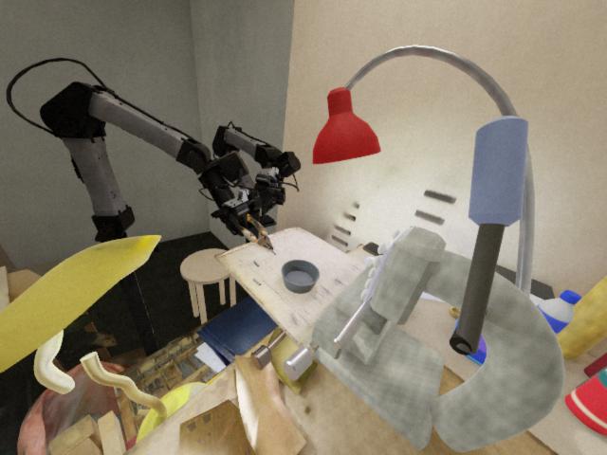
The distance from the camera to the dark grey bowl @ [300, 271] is 51.9 centimetres.
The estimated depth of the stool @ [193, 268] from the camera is 111.1 centimetres.
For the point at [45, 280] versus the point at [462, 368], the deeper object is the point at [462, 368].
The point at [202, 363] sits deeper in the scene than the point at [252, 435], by 30.9 centimetres.
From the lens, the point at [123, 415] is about 49.3 centimetres away.
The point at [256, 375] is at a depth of 39.2 centimetres.
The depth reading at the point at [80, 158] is 48.4 centimetres.
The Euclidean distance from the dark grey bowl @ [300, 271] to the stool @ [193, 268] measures 84.3 centimetres.
